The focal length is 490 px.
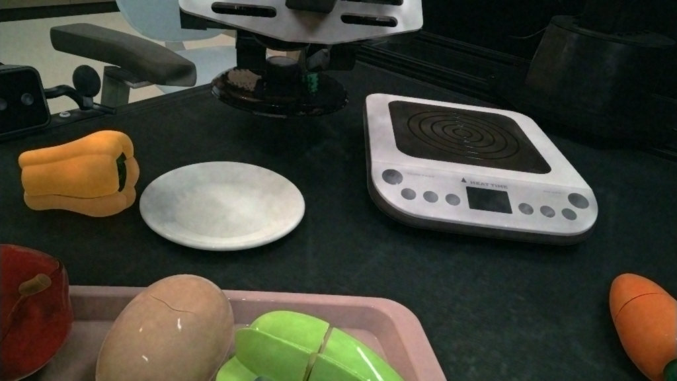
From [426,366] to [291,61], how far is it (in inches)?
10.64

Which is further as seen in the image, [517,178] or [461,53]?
[461,53]

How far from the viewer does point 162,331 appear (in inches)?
6.56

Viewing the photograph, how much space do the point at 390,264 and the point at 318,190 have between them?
0.087 metres

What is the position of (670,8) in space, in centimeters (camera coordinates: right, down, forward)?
(43.2, -23.7, 63.3)

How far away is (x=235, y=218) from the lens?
299mm

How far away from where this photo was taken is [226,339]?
0.186m

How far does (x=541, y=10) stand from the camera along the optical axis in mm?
703

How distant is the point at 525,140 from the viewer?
39.2 centimetres

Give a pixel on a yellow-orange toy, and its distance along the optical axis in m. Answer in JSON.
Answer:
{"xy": [77, 170], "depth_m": 0.258}

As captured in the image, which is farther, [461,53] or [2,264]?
[461,53]

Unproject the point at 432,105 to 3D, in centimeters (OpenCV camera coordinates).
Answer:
(8.4, -7.6, 43.5)

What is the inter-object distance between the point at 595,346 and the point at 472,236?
98mm

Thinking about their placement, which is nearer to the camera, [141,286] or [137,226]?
[141,286]

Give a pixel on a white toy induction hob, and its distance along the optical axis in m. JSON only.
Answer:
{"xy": [465, 188], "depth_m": 0.317}

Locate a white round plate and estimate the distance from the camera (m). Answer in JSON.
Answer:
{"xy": [220, 204], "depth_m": 0.310}

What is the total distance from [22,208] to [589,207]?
35.2 cm

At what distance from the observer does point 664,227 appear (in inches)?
14.53

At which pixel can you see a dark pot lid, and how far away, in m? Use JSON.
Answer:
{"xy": [264, 99], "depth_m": 0.360}

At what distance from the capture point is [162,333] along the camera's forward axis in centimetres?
16.6

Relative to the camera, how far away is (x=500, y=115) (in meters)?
0.437
